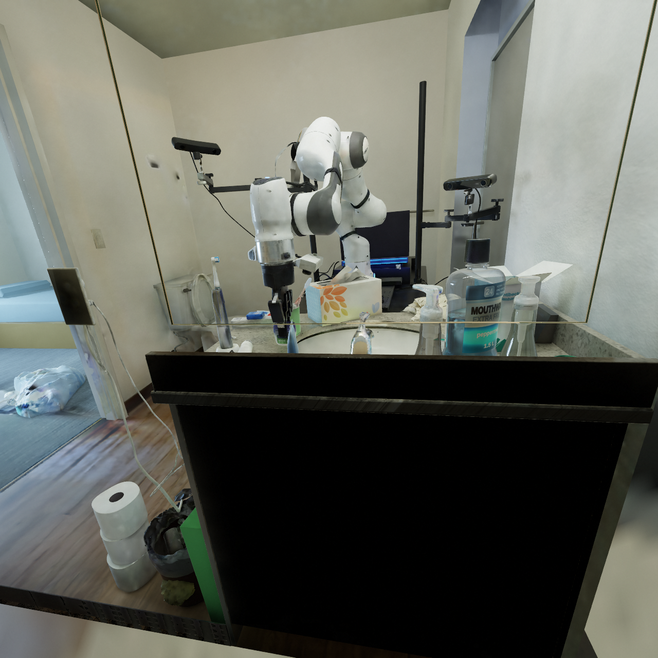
> Pixel (531, 534) is how far from the camera? Use millimetres.
631 millimeters, roughly.
> Compute the depth of pixel (69, 267) in camera coordinates. Use millimetres.
1785 millimeters.
> What depth would a depth sensor at the camera report for pixel (495, 293)? Use millimetres.
Roughly 572 millimeters.
> Roughly how far is pixel (69, 267) from pixel (296, 508) in the actual scene? Use millimetres.
1907 millimeters or so.
> Which object lies further away from the lens, pixel (184, 602) or pixel (148, 314)?
Pixel (148, 314) sits farther back.
> Pixel (296, 508) is it farther from camera than pixel (130, 396)?
nope
